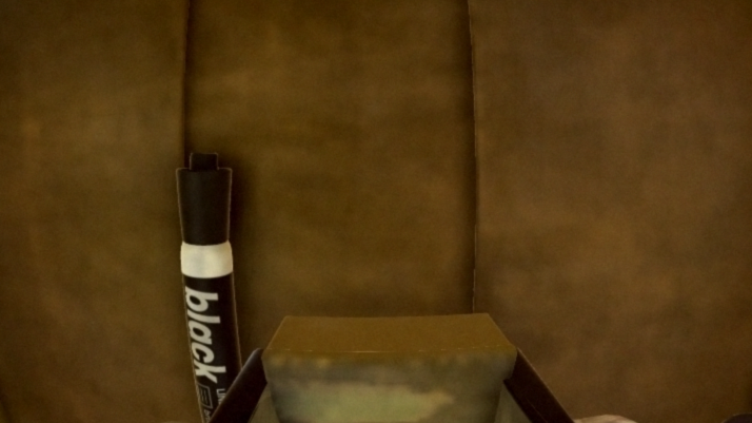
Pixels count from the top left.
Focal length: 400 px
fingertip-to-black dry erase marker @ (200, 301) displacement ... 0.06 metres to the left, 0.01 metres up, 0.03 metres forward
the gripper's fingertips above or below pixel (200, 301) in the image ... below
